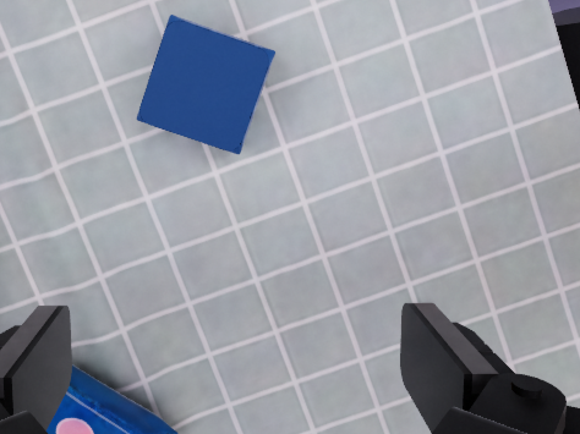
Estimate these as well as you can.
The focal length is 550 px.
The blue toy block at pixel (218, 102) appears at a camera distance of 285mm.
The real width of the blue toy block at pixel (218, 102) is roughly 57mm.
